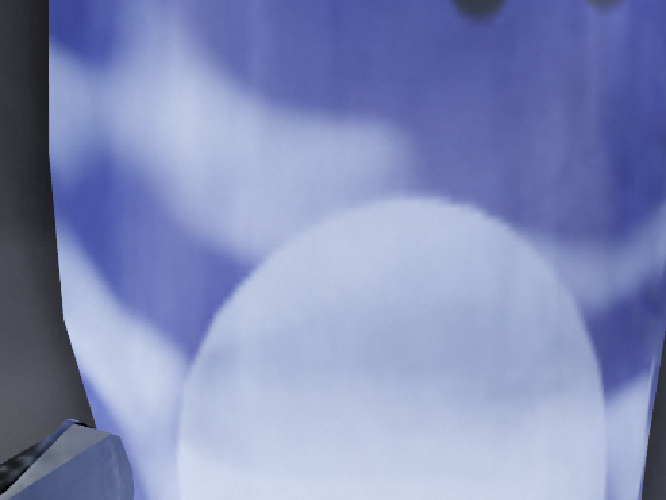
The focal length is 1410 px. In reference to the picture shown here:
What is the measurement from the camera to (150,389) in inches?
6.34

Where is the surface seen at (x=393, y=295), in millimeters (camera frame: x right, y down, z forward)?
(6, 5, 149)

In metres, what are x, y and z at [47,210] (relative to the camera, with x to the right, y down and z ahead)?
(-0.035, -0.005, 0.181)

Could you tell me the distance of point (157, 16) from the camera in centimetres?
14.0

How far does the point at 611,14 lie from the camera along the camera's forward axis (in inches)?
5.38

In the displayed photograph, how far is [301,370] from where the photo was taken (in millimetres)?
153

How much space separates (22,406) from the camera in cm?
19.1

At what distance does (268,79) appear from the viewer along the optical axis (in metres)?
0.138

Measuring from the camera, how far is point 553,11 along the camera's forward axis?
13.5 centimetres

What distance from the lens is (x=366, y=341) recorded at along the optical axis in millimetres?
151

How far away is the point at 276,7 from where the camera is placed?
0.443ft

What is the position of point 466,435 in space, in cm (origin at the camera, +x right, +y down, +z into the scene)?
(1.5, 2.0, 15.6)
